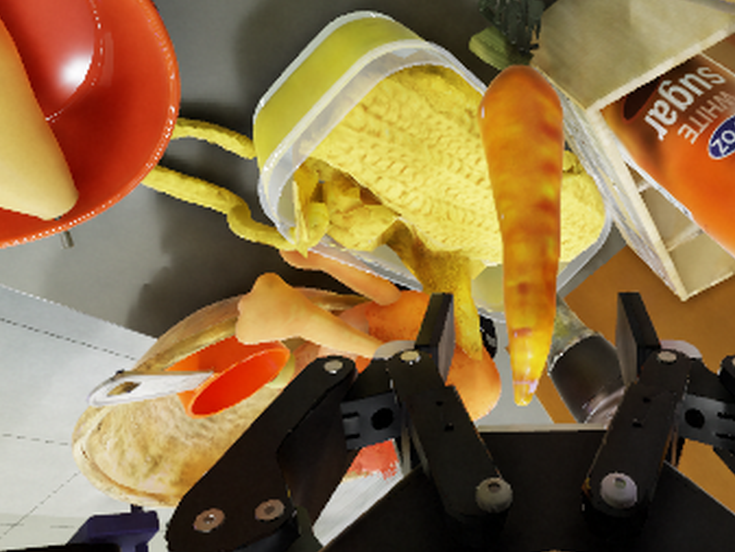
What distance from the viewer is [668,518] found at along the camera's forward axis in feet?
0.347

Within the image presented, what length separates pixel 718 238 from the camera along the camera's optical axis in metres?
0.260

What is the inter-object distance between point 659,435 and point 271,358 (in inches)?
12.46

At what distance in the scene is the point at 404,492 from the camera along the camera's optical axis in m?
0.125

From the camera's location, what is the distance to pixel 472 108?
287 mm

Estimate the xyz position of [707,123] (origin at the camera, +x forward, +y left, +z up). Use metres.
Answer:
(0.249, -0.165, 0.074)

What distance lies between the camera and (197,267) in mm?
379

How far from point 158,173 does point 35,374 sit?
1445mm

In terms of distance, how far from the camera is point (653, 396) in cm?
12.5

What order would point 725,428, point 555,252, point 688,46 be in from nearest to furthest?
point 725,428 < point 555,252 < point 688,46

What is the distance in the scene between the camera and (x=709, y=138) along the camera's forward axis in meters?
0.247

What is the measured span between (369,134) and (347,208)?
0.161ft

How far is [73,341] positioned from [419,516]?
1582 millimetres

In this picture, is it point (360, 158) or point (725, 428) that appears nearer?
point (725, 428)

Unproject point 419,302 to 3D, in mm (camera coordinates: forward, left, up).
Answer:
(339, -33, -13)

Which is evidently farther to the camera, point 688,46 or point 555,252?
point 688,46

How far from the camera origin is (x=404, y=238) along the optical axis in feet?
1.166
